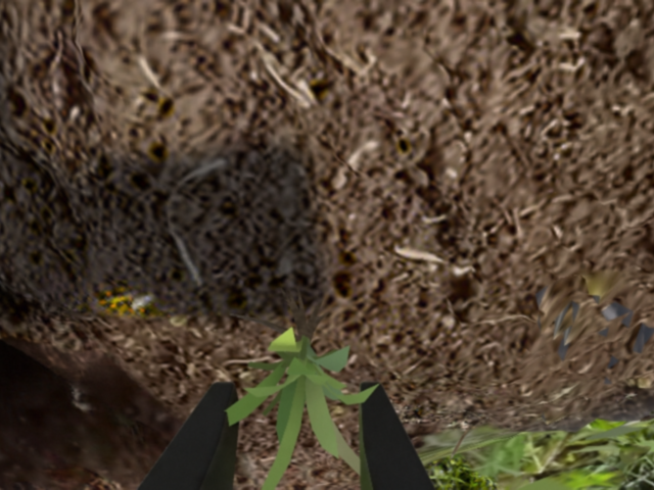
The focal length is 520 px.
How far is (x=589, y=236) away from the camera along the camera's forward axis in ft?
0.572

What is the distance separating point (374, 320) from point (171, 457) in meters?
0.113

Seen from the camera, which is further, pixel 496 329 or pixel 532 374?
pixel 532 374

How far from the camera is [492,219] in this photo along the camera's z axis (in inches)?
6.50

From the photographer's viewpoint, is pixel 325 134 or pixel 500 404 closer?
pixel 325 134

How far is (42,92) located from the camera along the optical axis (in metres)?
0.152

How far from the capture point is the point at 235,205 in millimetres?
168

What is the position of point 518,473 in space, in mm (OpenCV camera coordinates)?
(136, 162, 367)

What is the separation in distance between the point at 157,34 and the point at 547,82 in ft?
0.369

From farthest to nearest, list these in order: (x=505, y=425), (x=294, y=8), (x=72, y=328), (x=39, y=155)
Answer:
1. (x=505, y=425)
2. (x=72, y=328)
3. (x=39, y=155)
4. (x=294, y=8)

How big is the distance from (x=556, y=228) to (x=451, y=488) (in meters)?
0.276

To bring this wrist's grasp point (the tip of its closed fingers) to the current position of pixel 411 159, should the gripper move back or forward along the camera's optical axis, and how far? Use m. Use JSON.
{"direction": "forward", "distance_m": 0.055}

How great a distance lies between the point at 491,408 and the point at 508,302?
66 millimetres

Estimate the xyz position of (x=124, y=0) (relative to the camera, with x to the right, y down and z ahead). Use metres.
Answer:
(-0.054, -0.065, 0.139)

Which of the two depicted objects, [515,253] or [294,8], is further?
[515,253]

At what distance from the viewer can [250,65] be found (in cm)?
15.1

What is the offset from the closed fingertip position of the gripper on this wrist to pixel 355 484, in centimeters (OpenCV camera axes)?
(2.1, 9.0, 15.6)

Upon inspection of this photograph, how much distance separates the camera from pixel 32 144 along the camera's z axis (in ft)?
0.526

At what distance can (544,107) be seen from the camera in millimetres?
159

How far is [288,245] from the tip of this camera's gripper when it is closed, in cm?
7.7

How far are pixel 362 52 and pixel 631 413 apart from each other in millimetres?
233

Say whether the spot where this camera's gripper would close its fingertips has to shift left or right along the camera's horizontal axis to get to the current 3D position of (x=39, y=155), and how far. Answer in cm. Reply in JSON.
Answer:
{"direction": "left", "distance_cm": 8.1}

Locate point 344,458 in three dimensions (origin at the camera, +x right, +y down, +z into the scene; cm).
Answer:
(0.3, 4.1, 10.0)

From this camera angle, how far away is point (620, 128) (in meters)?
0.158

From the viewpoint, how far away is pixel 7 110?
15.6cm

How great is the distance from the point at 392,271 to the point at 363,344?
0.032 metres

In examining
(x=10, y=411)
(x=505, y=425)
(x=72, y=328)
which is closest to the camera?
(x=72, y=328)
